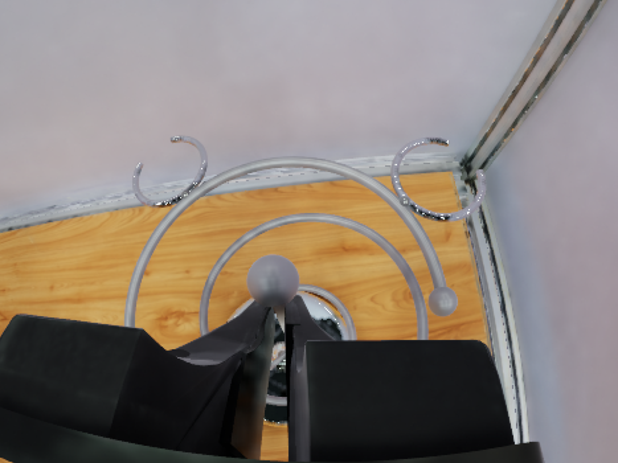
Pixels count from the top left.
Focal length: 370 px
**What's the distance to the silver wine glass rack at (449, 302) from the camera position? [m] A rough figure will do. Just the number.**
0.14

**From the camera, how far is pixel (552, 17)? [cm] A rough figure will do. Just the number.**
24

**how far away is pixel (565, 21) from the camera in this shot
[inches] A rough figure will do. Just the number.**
9

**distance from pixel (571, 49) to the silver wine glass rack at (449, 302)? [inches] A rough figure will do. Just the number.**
12

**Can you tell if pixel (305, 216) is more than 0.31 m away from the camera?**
No

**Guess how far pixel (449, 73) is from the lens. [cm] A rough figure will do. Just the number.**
33

